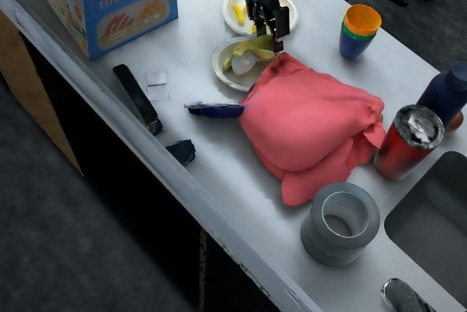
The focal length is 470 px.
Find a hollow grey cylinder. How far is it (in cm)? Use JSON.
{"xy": [366, 219], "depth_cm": 78.1}
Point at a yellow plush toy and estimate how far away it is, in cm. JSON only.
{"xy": [257, 45], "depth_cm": 99.1}
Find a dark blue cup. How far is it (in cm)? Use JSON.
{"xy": [348, 49], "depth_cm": 105.3}
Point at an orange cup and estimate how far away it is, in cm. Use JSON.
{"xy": [365, 26], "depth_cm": 106.7}
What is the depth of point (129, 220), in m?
1.700
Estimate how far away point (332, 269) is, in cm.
81.6
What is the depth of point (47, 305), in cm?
151.4
